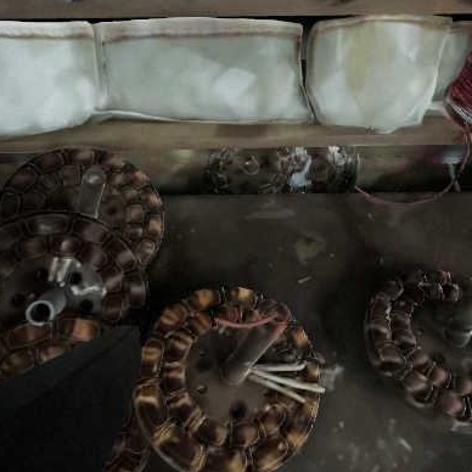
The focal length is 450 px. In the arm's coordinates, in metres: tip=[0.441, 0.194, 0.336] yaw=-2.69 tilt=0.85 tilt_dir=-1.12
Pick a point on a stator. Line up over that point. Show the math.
Stator: at (427, 332)
Where the gripper would land: (299, 469)
Gap right in the picture ~ 0.100 m
Gap up in the picture ~ 0.086 m
Picture right, in the arm's axes = (cos(yaw), sin(yaw)) = (cos(-2.69), sin(-2.69)) = (-0.900, -0.436)
Picture up, in the arm's axes = (-sin(yaw), cos(yaw)) = (0.436, -0.900)
Move = gap right * picture right + gap up * picture up = 0.100 * (-0.900, -0.436) + 0.086 * (0.436, -0.900) = (-0.053, -0.121) m
New position = tip + move = (0.441, 0.194) + (-0.053, -0.121) = (0.388, 0.073) m
Distance to move = sqrt((-0.053)**2 + (-0.121)**2) = 0.132 m
Lined up before the move (within 0.02 m)? 0.132 >= 0.02, so no
